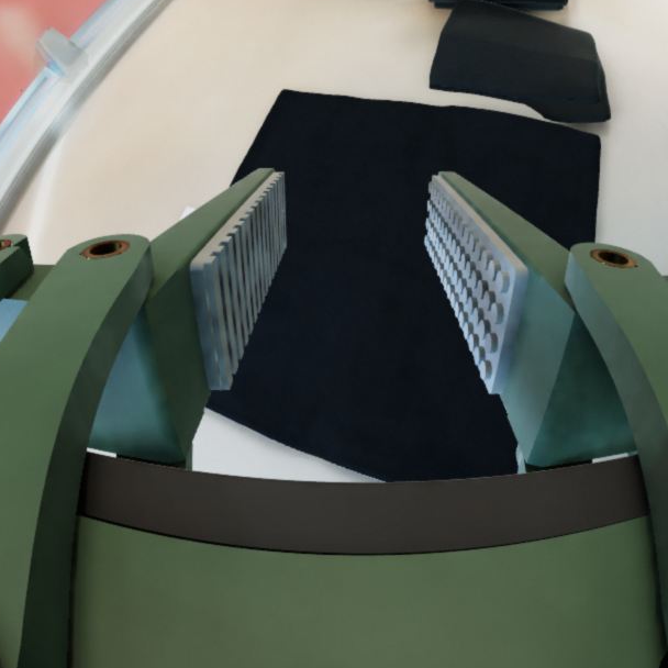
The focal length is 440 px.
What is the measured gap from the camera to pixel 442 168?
0.326m

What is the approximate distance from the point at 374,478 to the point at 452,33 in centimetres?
41.3

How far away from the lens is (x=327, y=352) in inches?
12.10

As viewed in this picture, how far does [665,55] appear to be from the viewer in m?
0.303

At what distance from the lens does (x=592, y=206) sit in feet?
0.935

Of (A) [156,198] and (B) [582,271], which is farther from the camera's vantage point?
(A) [156,198]

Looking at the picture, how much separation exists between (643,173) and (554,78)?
0.124 meters

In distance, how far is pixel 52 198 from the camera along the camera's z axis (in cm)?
46.3

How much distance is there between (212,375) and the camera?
0.065m

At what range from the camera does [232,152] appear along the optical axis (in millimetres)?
397

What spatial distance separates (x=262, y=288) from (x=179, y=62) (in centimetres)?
56.5

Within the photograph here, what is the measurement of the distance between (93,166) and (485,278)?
21.33 inches

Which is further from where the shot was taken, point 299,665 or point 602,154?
point 602,154

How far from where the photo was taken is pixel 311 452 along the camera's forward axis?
0.289 meters

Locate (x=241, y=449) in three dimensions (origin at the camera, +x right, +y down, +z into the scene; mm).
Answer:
(-67, 86, 306)

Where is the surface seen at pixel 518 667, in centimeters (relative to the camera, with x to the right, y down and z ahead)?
(0.8, 1.5, 1.4)

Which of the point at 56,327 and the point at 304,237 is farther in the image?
the point at 304,237
